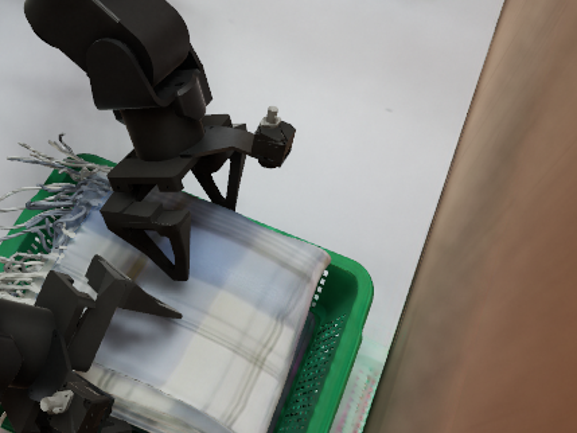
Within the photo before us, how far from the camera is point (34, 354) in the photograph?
428 mm

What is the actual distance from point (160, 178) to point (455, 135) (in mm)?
486

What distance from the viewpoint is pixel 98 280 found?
1.538 ft

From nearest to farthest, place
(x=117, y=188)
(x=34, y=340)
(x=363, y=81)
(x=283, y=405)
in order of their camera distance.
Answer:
(x=34, y=340), (x=117, y=188), (x=283, y=405), (x=363, y=81)

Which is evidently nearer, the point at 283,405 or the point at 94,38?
the point at 94,38

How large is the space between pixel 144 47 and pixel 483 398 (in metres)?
0.306

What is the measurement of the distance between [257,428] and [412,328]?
0.646 feet

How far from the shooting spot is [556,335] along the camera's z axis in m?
0.263

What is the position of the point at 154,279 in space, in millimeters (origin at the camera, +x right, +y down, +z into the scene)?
(-116, 54, 553)

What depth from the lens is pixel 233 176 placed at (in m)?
0.579

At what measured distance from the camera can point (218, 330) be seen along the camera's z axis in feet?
1.765

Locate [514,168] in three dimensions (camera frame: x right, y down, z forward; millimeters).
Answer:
(160, -34, 457)

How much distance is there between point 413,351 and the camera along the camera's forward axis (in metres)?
0.578

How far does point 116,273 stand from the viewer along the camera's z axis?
0.458 m

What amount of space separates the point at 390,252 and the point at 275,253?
0.229 meters

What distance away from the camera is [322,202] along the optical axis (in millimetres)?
783

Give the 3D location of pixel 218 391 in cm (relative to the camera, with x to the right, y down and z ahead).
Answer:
(-5.6, 14.1, 51.9)

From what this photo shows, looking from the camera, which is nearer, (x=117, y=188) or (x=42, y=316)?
(x=42, y=316)

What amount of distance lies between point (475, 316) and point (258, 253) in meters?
0.222

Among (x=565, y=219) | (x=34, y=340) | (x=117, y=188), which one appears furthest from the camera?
(x=117, y=188)

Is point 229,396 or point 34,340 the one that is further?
point 229,396

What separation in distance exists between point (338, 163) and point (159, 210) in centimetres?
36.7

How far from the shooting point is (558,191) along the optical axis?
33.3 centimetres
